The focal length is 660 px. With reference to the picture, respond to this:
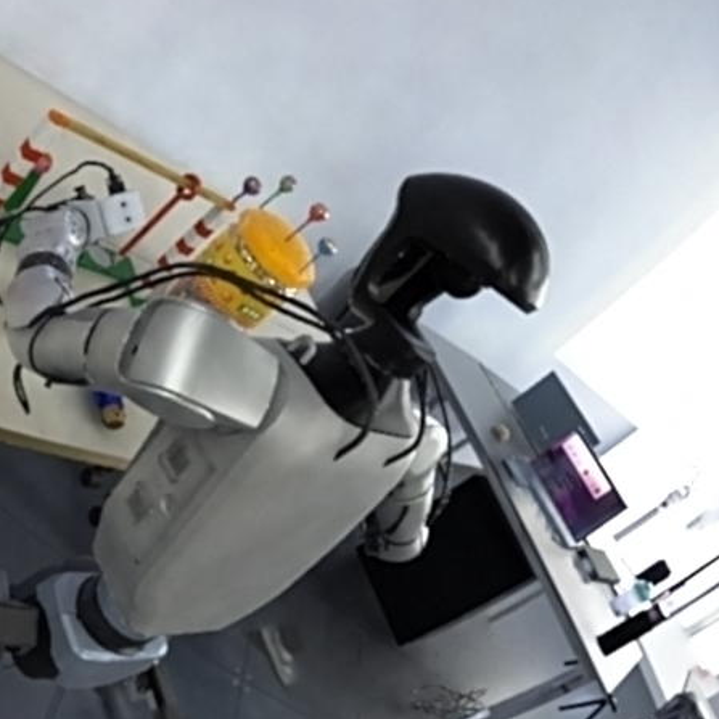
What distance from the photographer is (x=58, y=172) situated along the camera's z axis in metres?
0.970

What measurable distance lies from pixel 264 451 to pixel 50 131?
0.436 meters

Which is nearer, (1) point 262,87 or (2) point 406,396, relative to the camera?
(2) point 406,396

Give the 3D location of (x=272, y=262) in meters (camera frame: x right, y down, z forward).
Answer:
(-0.124, -0.137, 0.934)

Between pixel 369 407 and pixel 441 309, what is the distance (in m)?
2.029

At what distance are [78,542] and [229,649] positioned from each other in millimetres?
540

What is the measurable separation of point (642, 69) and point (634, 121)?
0.754 ft

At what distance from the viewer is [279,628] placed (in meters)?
2.001

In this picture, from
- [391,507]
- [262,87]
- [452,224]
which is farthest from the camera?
[262,87]

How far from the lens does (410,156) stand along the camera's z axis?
1725mm

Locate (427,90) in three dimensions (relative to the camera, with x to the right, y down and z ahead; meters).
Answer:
(0.182, -0.660, 1.558)

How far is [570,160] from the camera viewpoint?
81.56 inches

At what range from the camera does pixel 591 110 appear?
1908mm

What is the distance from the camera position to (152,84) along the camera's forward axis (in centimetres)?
122.6

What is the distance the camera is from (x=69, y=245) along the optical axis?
2.200 feet

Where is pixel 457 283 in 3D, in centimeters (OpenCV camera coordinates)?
(7.4, -5.5, 49.7)

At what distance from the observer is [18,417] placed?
63.0 centimetres

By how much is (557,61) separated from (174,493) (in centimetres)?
164.3

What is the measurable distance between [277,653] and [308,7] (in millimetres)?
1780

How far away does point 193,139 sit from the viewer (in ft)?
4.544

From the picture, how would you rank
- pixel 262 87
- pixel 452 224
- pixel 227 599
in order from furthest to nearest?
pixel 262 87
pixel 227 599
pixel 452 224

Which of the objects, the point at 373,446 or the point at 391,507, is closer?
the point at 373,446
